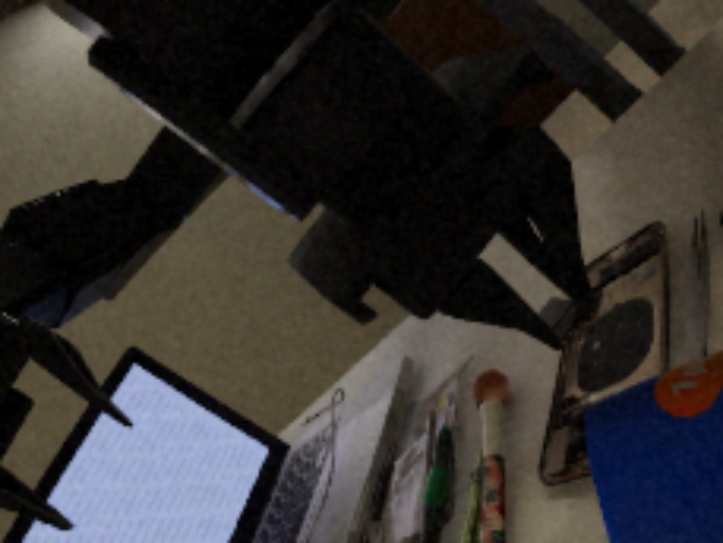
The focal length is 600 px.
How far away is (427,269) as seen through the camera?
0.175 m

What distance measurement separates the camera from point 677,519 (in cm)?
11.4

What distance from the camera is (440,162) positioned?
171mm

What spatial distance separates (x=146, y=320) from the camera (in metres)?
1.863

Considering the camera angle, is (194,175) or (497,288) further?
(194,175)

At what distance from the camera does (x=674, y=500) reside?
0.115 metres

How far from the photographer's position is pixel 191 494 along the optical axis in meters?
0.568

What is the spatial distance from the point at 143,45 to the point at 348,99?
5.5 cm

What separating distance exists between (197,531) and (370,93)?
20.68 inches

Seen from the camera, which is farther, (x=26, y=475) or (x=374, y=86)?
(x=26, y=475)

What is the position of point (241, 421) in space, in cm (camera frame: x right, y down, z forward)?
(-13.6, 16.8, 65.4)

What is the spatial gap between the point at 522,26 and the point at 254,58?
66.0 cm

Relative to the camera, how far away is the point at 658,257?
0.983ft

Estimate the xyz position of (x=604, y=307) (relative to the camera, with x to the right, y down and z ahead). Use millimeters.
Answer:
(137, 19, 319)

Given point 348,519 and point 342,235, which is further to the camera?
point 348,519

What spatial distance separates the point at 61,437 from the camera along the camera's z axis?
57.66 inches

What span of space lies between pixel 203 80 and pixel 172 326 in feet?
6.109
